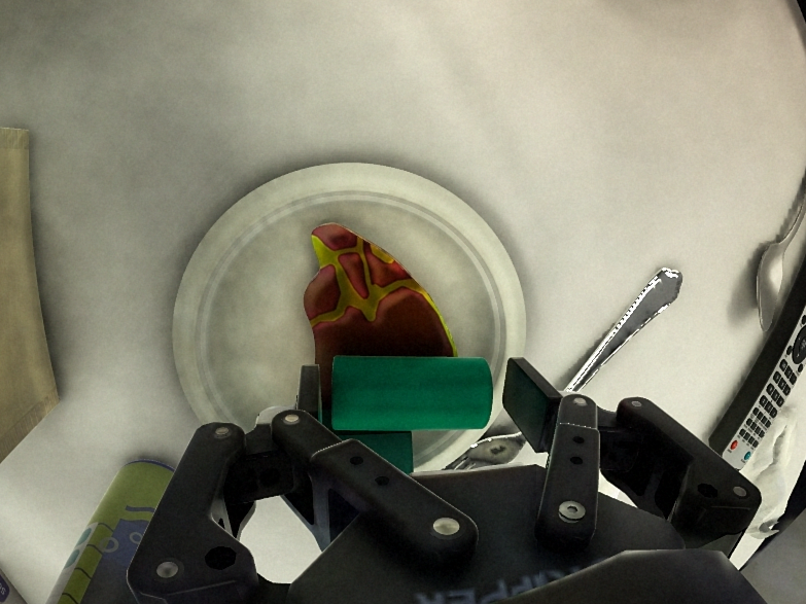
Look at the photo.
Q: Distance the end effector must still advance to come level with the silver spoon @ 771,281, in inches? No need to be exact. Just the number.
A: 1
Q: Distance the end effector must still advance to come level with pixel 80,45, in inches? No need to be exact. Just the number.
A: 1
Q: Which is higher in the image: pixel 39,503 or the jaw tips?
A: the jaw tips
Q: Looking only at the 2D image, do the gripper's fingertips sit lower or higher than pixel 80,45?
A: lower
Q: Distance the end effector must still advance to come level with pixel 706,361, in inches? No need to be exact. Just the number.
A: 1
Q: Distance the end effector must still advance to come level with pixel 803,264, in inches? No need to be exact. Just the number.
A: 1
